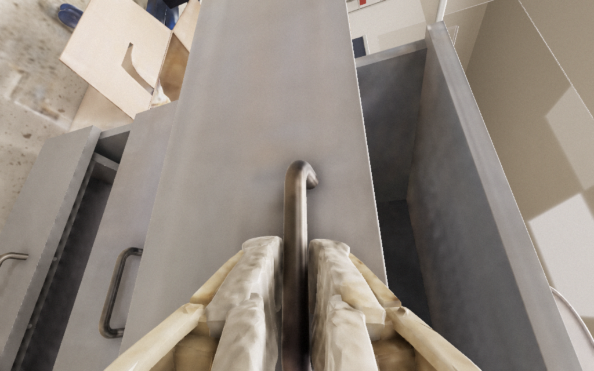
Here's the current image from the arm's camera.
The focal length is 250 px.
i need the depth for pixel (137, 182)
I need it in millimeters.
396
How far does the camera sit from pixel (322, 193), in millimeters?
135
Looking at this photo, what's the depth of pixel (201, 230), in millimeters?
152
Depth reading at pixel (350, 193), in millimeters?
130
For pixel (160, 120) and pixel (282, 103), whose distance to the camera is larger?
pixel (160, 120)
